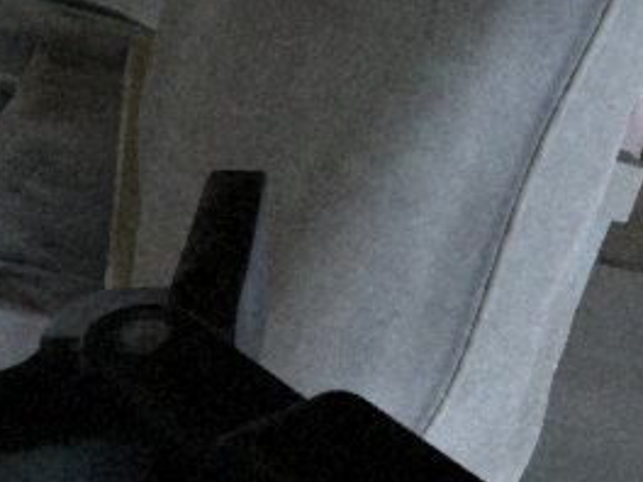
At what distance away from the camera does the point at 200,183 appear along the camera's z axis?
24.9cm

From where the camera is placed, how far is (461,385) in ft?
0.755

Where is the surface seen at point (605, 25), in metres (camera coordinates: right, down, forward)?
(0.047, -0.035, 0.198)

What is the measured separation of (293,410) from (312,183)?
0.426ft

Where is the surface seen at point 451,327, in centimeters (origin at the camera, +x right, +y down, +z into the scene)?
(2.4, 1.6, 22.2)

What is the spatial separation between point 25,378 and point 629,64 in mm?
134

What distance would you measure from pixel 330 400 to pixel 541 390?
0.207 m

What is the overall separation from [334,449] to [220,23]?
0.605 feet

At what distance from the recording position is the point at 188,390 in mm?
103

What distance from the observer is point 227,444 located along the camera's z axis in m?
0.093

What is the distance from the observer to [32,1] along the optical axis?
1.779ft

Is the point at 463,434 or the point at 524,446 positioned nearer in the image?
the point at 463,434

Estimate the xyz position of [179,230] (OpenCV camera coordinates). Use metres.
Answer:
(-0.029, -0.002, 0.256)

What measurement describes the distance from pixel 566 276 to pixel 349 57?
3.45 inches

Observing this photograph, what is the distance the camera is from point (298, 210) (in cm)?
22.5

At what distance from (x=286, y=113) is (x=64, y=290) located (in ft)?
0.350

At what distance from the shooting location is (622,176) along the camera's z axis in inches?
23.53

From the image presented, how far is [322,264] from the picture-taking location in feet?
0.731

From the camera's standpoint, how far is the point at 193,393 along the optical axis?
102 millimetres
